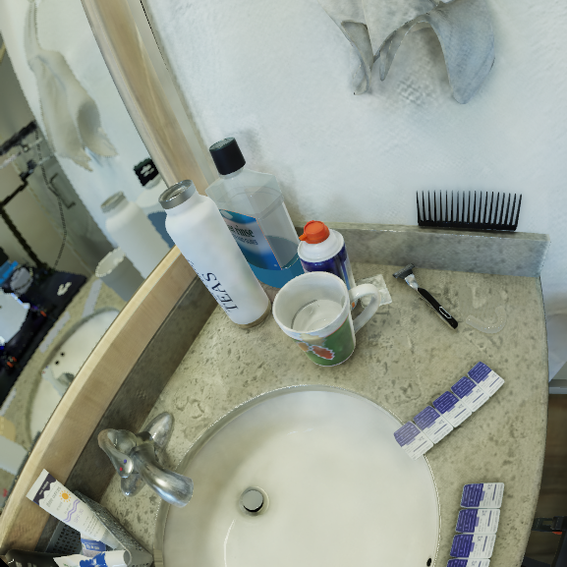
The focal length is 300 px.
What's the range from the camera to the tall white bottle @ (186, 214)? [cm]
Around 34.3 centimeters.
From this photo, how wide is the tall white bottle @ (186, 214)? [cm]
About 7.1 centimeters across.
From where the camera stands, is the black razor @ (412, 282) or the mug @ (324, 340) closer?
The mug, it seems.
